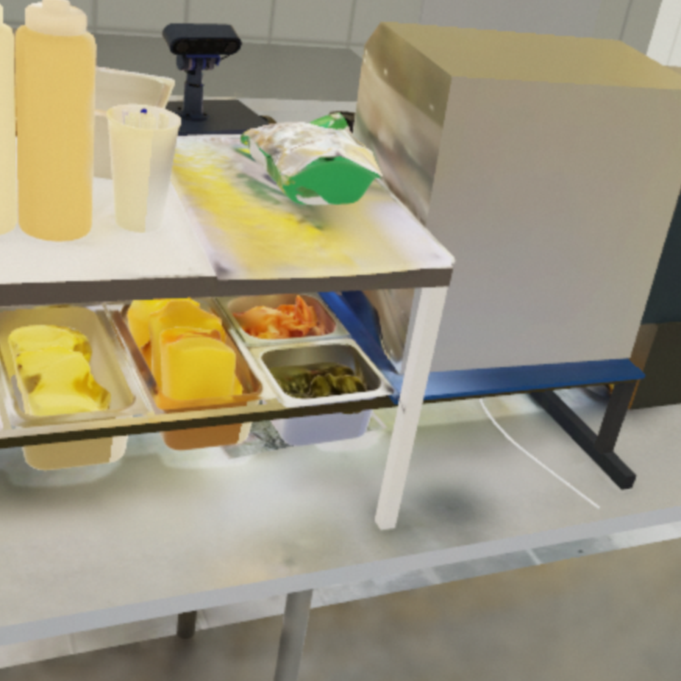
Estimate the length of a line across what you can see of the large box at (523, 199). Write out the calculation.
Real span ≈ 52.4 cm
Edge pixels: (510, 366), (537, 34)
Apparent span = √((537 - 510)² + (366 - 34)²) = 333 px
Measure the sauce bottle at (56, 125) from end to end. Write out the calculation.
Real span ≈ 24.5 cm
Edge pixels: (56, 36), (56, 242)
Apparent span = 242 - 36 = 206 px
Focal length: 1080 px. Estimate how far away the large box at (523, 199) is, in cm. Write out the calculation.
Depth = focal length × real span / apparent span = 1080 × 52.4 / 333 = 169.9 cm
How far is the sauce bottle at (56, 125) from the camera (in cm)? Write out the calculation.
Depth = focal length × real span / apparent span = 1080 × 24.5 / 206 = 128.4 cm
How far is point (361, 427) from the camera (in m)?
1.688
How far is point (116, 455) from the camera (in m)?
1.539
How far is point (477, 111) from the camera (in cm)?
149.4
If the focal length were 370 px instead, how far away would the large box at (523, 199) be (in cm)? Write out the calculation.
Depth = focal length × real span / apparent span = 370 × 52.4 / 333 = 58.2 cm
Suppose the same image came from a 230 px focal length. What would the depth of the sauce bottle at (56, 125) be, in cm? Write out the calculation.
Depth = focal length × real span / apparent span = 230 × 24.5 / 206 = 27.4 cm
